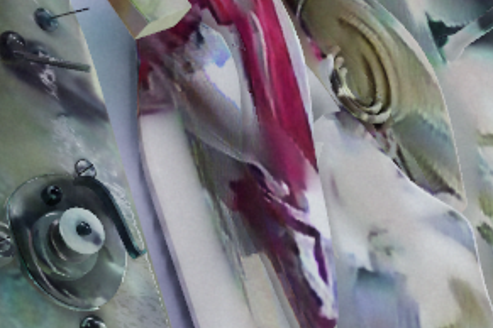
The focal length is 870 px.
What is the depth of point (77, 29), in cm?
42.3
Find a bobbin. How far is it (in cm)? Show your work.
Position in the image: (82, 225)
Edges: (53, 255), (96, 218)
Size in the image = √((96 − 53)² + (255 − 218)²) = 57 px
Real size ≈ 2.4 cm
Distance from the camera = focal length × real size ÷ size in the image = 870 × 2.4 ÷ 57 = 36.6 cm
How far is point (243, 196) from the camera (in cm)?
73.6
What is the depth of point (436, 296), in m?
0.828
